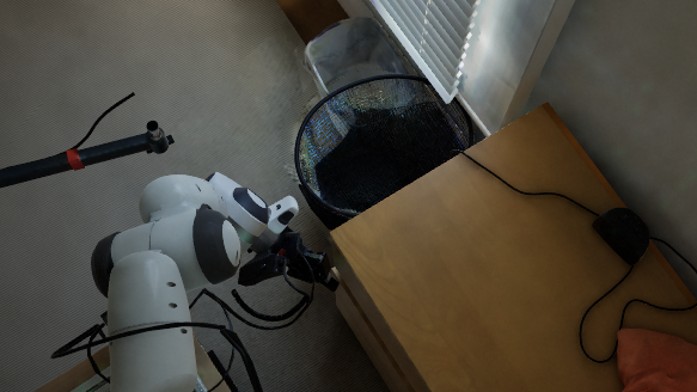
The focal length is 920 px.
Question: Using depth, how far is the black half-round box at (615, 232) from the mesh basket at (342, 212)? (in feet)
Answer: About 1.9 ft apart.

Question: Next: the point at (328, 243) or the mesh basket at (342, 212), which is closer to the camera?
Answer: The mesh basket at (342, 212) is nearer.

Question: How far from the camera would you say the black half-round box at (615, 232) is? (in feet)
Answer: The depth is 5.3 ft.

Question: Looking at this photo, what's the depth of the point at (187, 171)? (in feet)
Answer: Maybe 8.1 ft.

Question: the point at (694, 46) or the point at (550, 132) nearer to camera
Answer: I'd say the point at (694, 46).

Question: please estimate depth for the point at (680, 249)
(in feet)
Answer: 5.4 ft.

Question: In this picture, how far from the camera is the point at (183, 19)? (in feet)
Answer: 8.6 ft or so.

